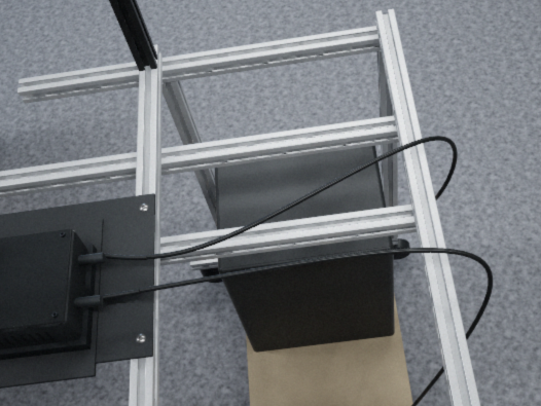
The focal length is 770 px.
Q: Tell me the distance from the viewpoint to the spot at (381, 143). In cm, please.
A: 76.6 centimeters
Q: how far the spot at (476, 283) from the spot at (479, 181)
In cm, please.
A: 19.4 centimeters
Q: From the camera, how far is the spot at (479, 181), in cm?
A: 130.9 centimeters
Q: Please verify whether the lens is less than 100 centimeters from the spot at (148, 148). Write 1 for yes and 0 for no.
A: 1
Q: Between the spot at (256, 148) and the spot at (192, 264), which is further from where the shot was taken?
A: the spot at (192, 264)
Q: Roughly how far is the spot at (192, 264) from the spot at (256, 148) in the actual scene, in cm?
A: 48.9 centimeters
Q: Checking: how far is the spot at (201, 395) from my camera right now, in cm?
A: 117.9 centimeters
